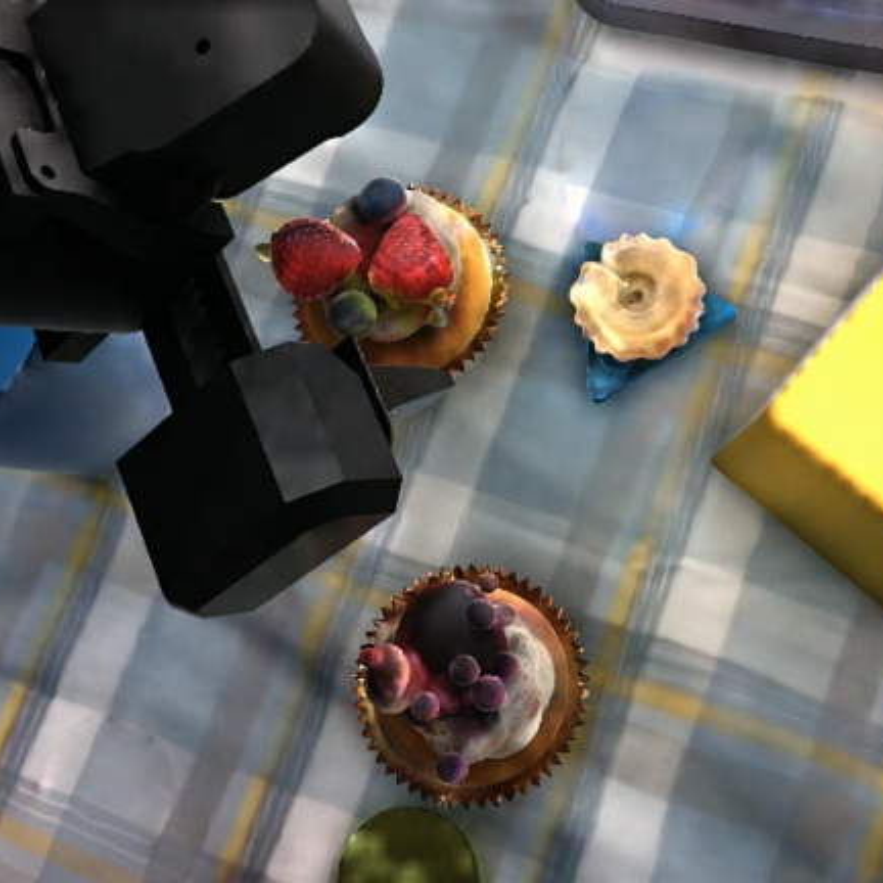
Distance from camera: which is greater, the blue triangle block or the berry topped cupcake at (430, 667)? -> The blue triangle block
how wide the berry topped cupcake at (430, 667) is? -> 2.7 in
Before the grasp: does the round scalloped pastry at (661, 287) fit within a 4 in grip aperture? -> Yes
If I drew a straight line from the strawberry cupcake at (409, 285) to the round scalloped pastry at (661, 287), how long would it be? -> 3.3 in
